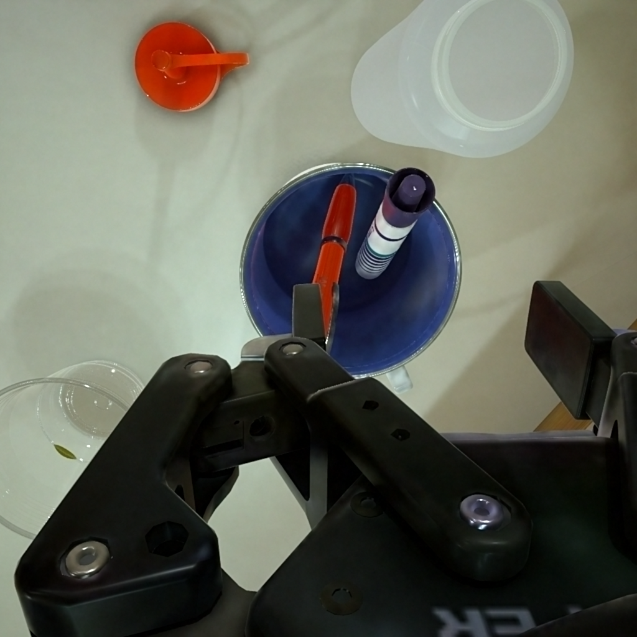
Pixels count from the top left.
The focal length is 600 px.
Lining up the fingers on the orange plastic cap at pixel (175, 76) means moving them 9.3cm left and 5.3cm up.
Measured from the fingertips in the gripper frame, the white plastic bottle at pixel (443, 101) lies 0.7cm right, 5.4cm up and 2.3cm forward.
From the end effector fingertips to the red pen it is 13.8cm.
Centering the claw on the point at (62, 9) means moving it 15.2cm left and 8.3cm up.
